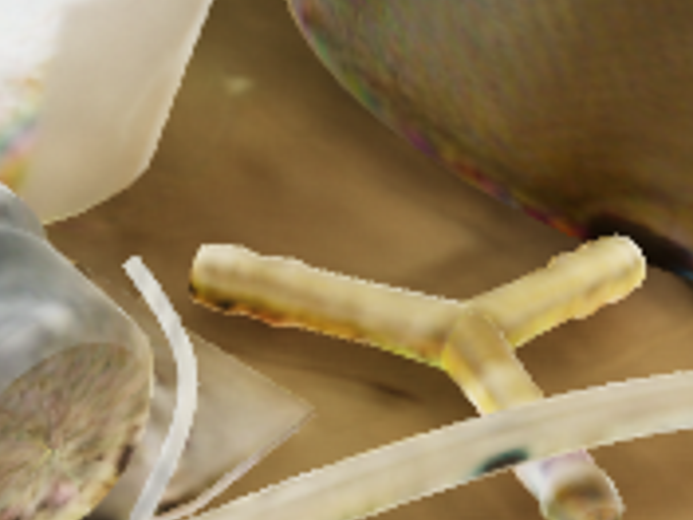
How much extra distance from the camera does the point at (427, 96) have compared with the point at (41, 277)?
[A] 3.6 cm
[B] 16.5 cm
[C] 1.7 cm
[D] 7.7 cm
[D] 7.7 cm
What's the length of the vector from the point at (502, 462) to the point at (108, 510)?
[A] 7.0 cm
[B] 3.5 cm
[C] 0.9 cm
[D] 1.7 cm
[B] 3.5 cm
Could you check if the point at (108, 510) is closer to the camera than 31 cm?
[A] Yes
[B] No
[A] Yes
